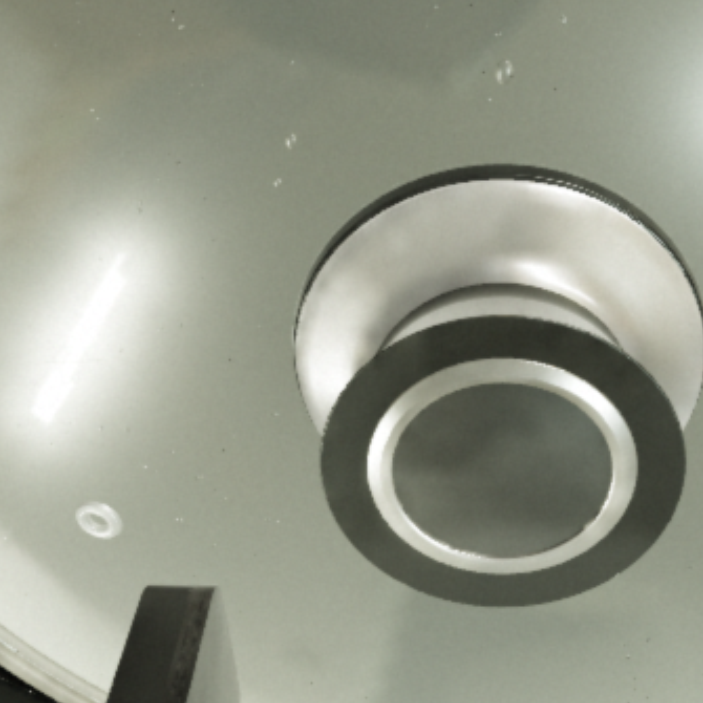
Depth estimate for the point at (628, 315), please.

133 millimetres

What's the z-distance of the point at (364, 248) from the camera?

136 millimetres

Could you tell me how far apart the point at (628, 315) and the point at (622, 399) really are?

19 millimetres

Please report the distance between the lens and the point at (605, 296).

132 millimetres

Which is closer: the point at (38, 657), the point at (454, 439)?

the point at (454, 439)

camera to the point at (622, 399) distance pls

118 millimetres

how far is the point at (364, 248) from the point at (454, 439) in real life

30 millimetres

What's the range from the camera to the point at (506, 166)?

131 millimetres

